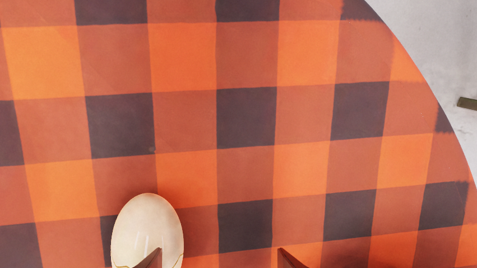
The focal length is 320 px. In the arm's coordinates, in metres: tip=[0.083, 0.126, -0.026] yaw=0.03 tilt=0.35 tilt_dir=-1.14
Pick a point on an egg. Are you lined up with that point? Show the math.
Egg: pixel (144, 215)
Going straight down, the gripper lands at: (206, 206)
Offset right in the picture ≈ -0.040 m
Offset up in the picture ≈ 0.016 m (measured in the arm's xy plane; from this camera angle, the point appears below the landing spot)
Picture right, in the arm's axes = (cos(yaw), sin(yaw)) = (cos(0.03), sin(0.03)) = (1.000, 0.030)
Picture up, in the arm's axes = (-sin(yaw), cos(yaw)) = (-0.030, 1.000)
Move = offset right · picture right + offset up · picture up = -0.040 · (1.000, 0.030) + 0.016 · (-0.030, 1.000) = (-0.040, 0.015) m
Goal = tip + move = (0.083, 0.126) + (-0.040, 0.015) = (0.043, 0.141) m
Length of the move = √((-0.040)² + 0.015²) = 0.043 m
Lined up (within 0.02 m)? 0.043 ≥ 0.02, so no
